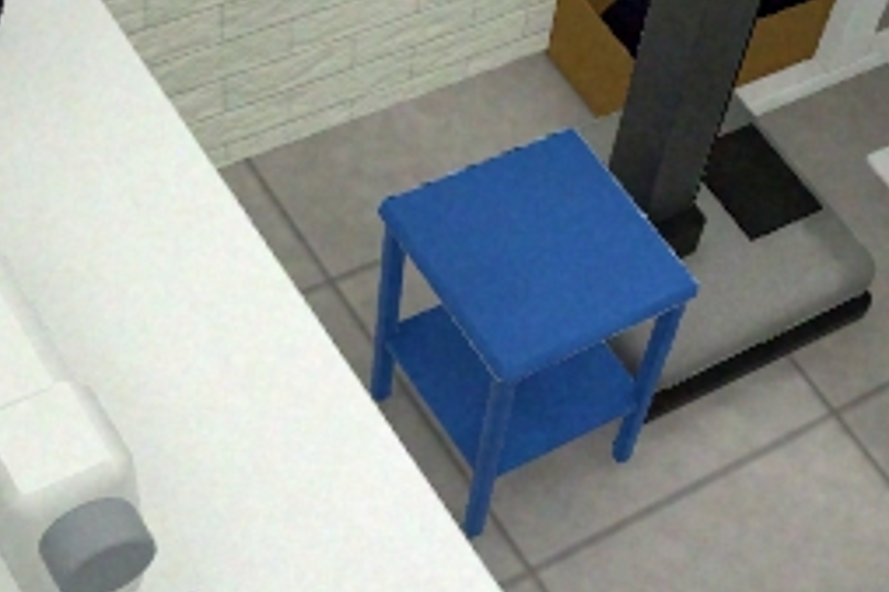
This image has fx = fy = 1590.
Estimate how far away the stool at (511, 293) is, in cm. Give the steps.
Actual span ≈ 42.9 cm
Endpoints: (451, 172), (584, 437)
Apparent span = √((584 − 451)² + (437 − 172)²) = 297 px
Distance = focal length × actual span ÷ apparent span = 1590 × 42.9 ÷ 297 = 229.7 cm
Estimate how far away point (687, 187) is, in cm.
235.5
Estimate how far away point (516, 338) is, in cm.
202.4
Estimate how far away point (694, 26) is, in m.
2.04
